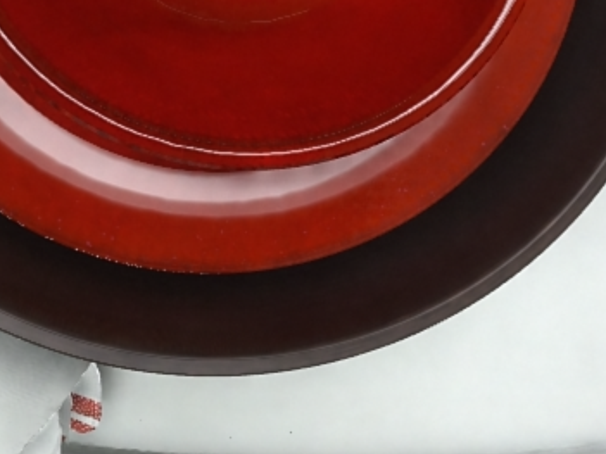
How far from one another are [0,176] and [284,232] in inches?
3.73

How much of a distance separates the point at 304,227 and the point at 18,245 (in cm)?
9.5

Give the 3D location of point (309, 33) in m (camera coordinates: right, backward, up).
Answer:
(0.003, -0.185, 0.060)

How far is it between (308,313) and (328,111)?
0.235 ft

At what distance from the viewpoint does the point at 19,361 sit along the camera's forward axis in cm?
18.7

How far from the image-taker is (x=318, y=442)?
0.919 ft

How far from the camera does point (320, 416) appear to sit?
274 millimetres

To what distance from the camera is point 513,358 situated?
0.291 metres

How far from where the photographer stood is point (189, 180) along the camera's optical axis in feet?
0.649

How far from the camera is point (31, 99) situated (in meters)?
0.177

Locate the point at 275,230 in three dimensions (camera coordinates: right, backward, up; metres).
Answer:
(-0.009, -0.206, -0.001)

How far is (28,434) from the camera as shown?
7.02 inches

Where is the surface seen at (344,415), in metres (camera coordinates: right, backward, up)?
(0.020, -0.277, -0.087)

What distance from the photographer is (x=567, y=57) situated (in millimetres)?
212

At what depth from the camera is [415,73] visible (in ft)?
0.528
